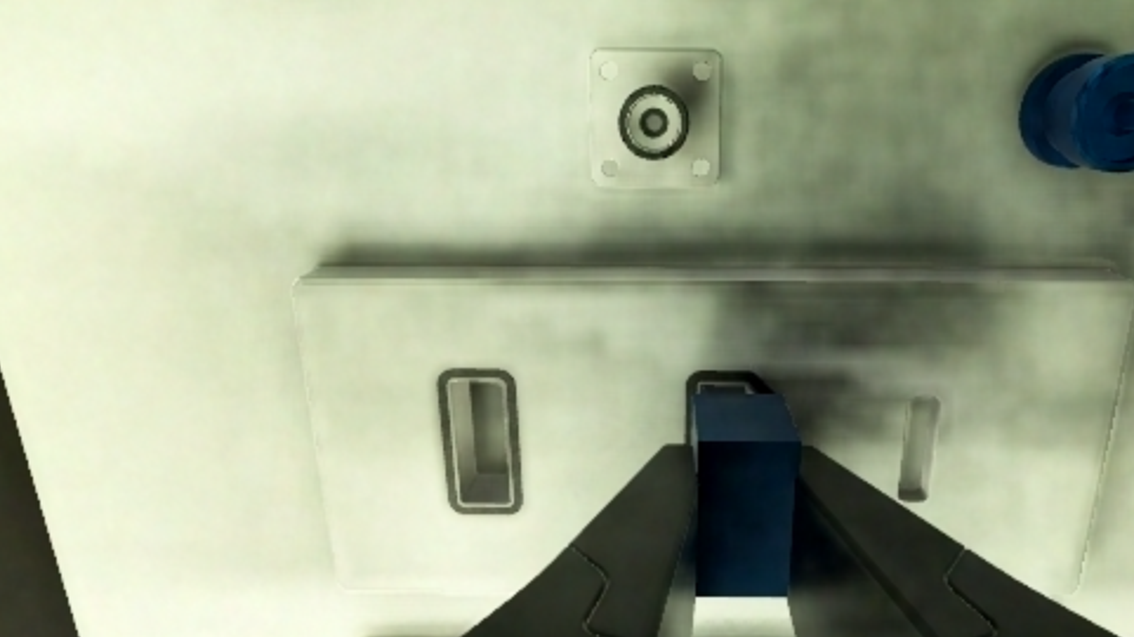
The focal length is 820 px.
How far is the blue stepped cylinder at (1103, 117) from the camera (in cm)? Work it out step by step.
True span ≈ 1.4 cm
Opposite edges: (1103, 54), (1103, 172)
Apparent span = 172 - 54 = 118 px
Distance = focal length * true span / apparent span = 820 * 1.4 / 118 = 9.7 cm
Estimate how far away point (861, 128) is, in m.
0.113
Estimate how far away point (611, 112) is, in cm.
11.1
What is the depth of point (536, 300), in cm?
11.3
